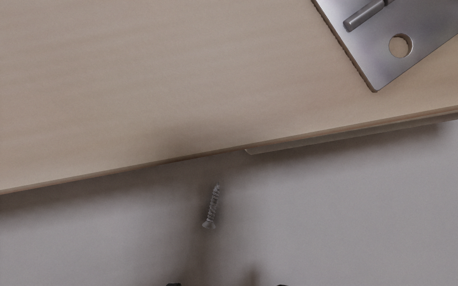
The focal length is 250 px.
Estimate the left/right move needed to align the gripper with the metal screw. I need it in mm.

Left by 8 mm.

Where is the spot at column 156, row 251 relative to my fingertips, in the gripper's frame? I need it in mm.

Left by 36 mm, then down by 14 mm, then forward by 33 mm.

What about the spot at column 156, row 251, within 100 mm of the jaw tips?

Yep.

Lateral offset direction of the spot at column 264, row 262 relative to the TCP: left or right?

Right.

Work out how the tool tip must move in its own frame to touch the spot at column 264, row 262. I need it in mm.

Right by 18 mm, then down by 19 mm, then forward by 32 mm.

